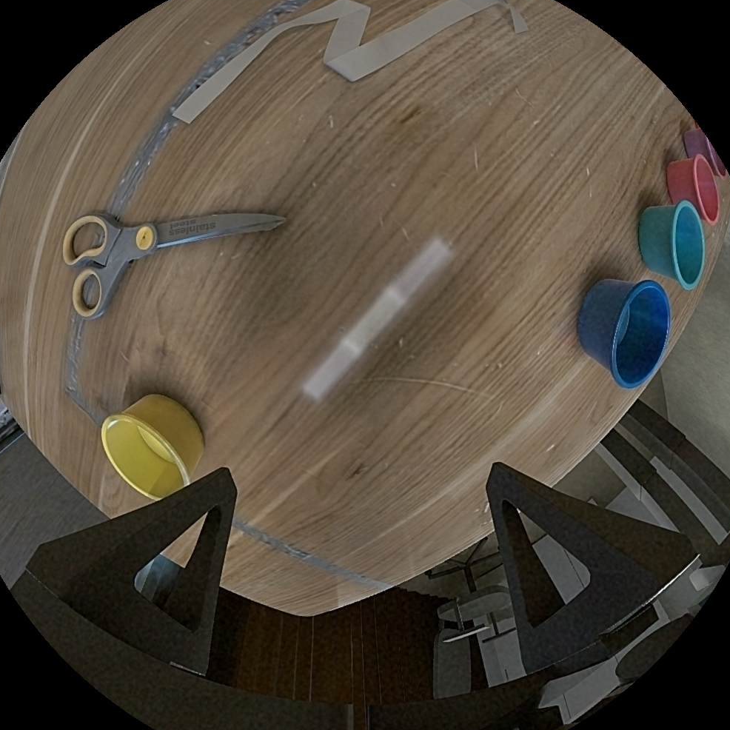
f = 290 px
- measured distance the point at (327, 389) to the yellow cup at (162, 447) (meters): 0.164
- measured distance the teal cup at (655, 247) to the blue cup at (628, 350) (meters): 0.090
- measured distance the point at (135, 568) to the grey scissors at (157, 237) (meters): 0.175
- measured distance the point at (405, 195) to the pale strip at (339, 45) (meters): 0.117
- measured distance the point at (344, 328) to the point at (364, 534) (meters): 0.209
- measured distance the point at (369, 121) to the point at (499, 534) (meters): 0.213
